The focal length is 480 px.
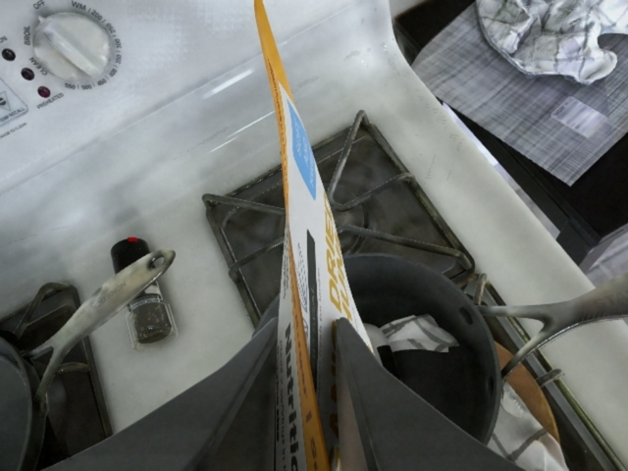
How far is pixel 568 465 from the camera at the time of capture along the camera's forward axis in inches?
15.60

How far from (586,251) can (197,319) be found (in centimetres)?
52.8

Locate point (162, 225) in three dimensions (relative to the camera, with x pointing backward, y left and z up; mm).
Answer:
(-563, 176, 12)

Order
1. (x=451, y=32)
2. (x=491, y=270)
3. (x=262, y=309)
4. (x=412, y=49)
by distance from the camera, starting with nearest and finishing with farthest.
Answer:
(x=491, y=270), (x=262, y=309), (x=451, y=32), (x=412, y=49)

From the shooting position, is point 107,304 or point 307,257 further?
point 107,304

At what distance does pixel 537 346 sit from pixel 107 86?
0.397 metres

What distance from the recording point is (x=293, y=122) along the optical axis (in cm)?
11.3

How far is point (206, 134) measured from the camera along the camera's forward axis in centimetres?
55.6

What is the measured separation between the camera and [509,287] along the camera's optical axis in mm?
444

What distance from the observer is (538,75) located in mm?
676

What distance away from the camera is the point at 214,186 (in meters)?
0.568

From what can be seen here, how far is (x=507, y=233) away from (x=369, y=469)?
44.8 centimetres

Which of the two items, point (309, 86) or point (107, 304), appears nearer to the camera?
point (107, 304)

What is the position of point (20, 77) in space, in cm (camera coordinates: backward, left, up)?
(-39.7, 23.9, 12.9)

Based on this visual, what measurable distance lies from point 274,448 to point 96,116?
423mm

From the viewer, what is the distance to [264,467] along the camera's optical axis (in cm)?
9.0

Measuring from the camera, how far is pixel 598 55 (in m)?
0.676
